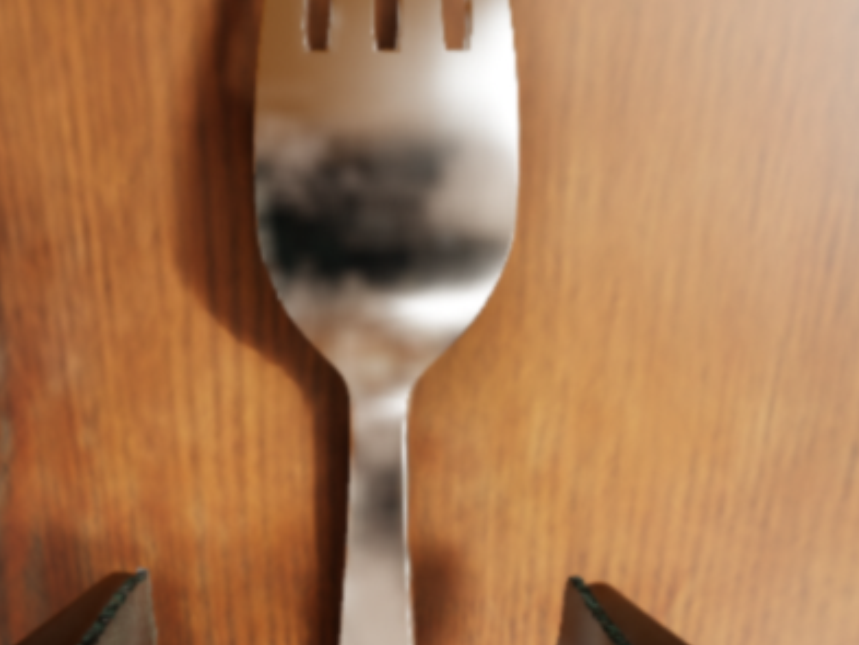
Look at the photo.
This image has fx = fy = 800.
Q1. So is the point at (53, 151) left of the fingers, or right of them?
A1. Left.

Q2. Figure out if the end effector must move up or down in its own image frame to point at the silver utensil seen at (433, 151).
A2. Up.

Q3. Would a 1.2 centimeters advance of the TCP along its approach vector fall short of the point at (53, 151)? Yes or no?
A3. Yes.

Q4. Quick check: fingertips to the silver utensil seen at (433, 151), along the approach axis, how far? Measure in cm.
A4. 0.6 centimeters.

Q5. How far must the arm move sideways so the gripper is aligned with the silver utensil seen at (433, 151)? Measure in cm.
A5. Right by 0.7 centimeters.

